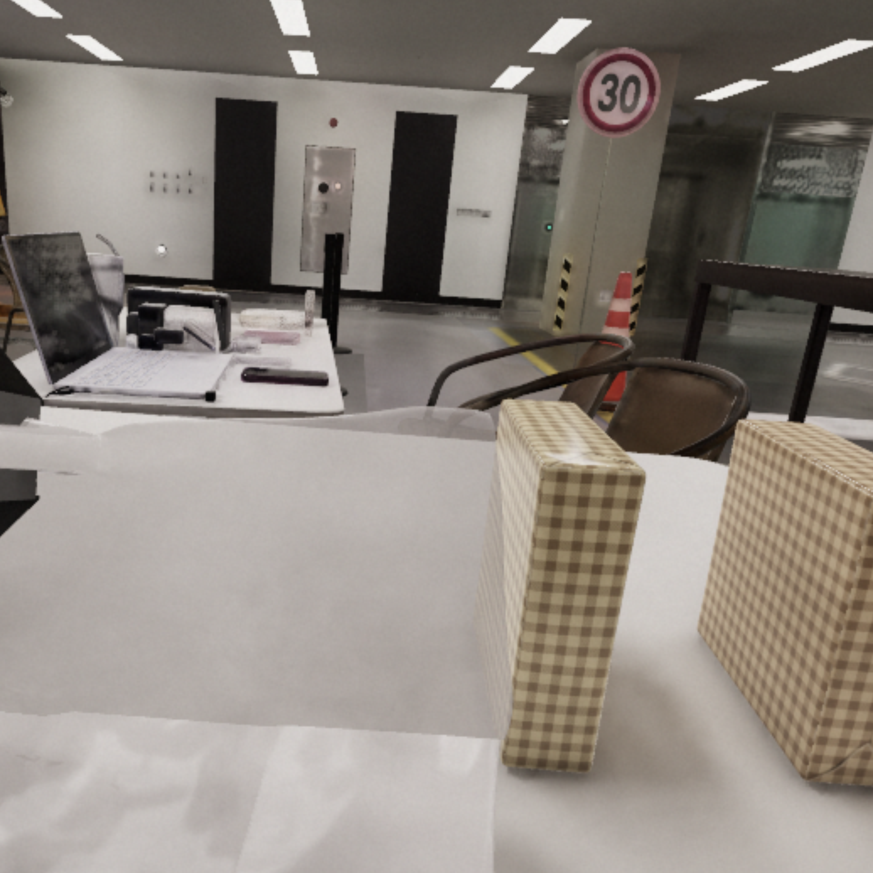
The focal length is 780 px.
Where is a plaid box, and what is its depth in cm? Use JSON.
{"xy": [848, 617], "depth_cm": 23.8}
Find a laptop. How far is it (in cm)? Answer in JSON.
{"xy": [95, 368], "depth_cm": 132.6}
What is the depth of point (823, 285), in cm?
139.0
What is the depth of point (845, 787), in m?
0.257
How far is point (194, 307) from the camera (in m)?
1.580
